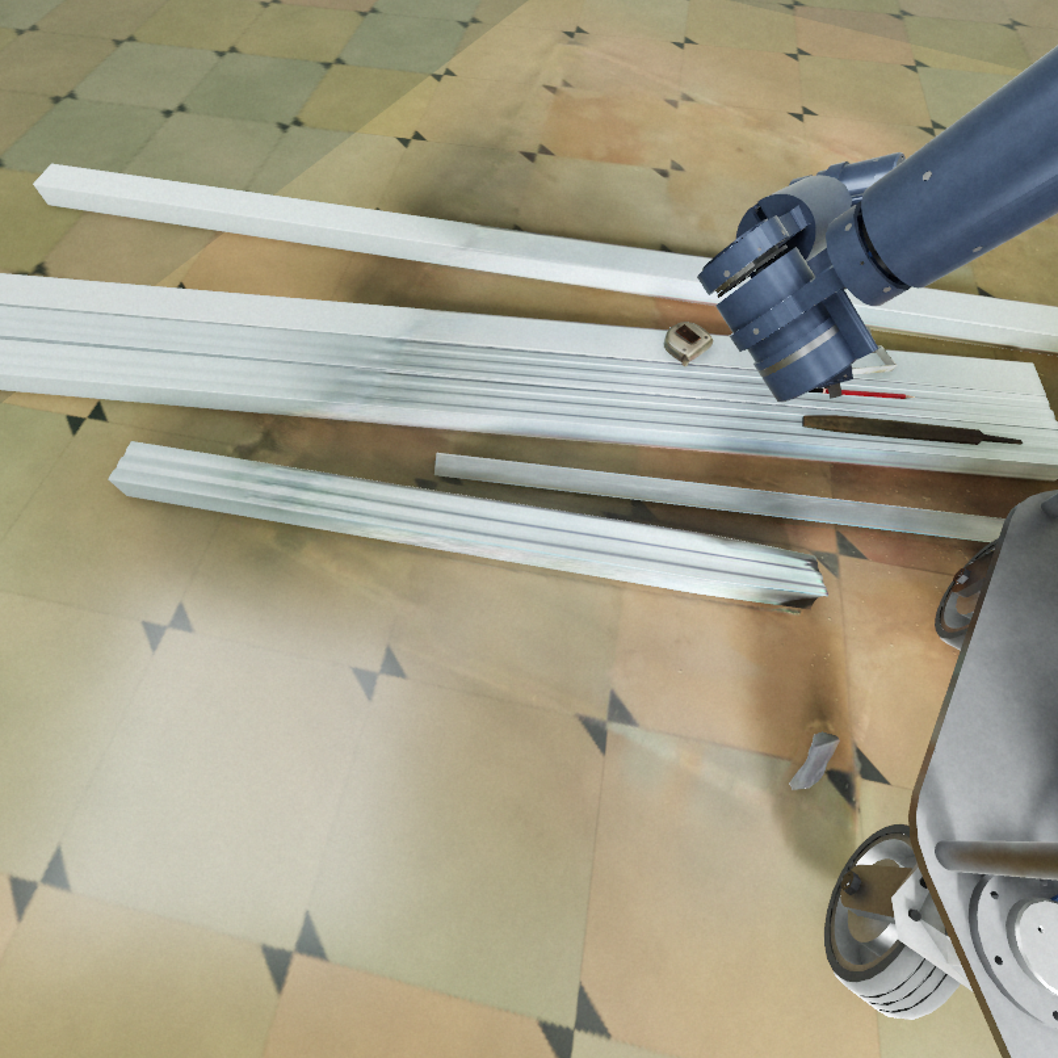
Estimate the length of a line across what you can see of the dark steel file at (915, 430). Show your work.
Actual span ≈ 33.1 cm
Endpoints: (802, 420), (1021, 440)
Apparent span = √((1021 − 802)² + (440 − 420)²) = 220 px
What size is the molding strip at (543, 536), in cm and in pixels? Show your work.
Actual span ≈ 102.5 cm
Endpoints: (117, 466), (824, 583)
Apparent span = √((824 − 117)² + (583 − 466)²) = 717 px
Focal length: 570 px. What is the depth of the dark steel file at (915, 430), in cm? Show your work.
Distance from the camera = focal length × actual span / apparent span = 570 × 33.1 / 220 = 85.8 cm
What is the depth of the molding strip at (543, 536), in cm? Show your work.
Distance from the camera = focal length × actual span / apparent span = 570 × 102.5 / 717 = 81.5 cm
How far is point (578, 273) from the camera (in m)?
1.09
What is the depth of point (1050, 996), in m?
0.38
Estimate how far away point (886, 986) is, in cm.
48.6
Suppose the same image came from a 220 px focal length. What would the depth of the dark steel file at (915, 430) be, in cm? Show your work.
Distance from the camera = focal length × actual span / apparent span = 220 × 33.1 / 220 = 33.1 cm
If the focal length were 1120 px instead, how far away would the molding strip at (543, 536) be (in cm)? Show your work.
Distance from the camera = focal length × actual span / apparent span = 1120 × 102.5 / 717 = 160.1 cm
